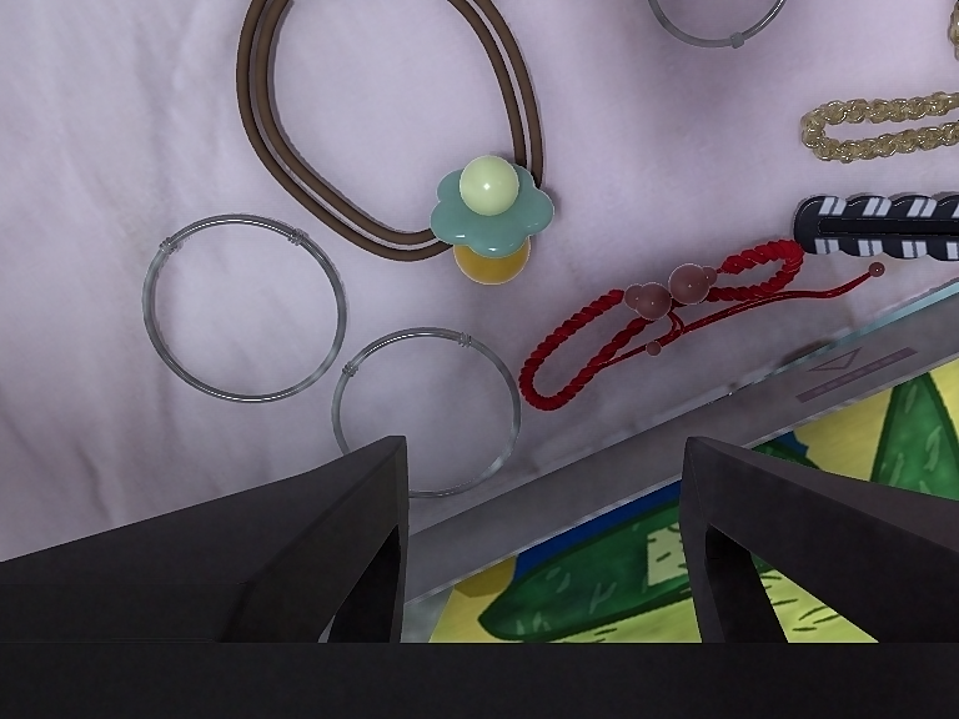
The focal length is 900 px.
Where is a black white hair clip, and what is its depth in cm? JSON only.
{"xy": [860, 216], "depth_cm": 19.6}
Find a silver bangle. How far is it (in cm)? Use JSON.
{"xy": [201, 224], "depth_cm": 19.5}
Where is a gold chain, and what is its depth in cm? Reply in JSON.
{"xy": [910, 144], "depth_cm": 19.2}
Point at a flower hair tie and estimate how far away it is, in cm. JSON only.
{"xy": [488, 206], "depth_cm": 17.5}
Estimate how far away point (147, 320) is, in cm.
20.4
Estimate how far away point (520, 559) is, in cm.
22.3
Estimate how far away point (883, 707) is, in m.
0.045
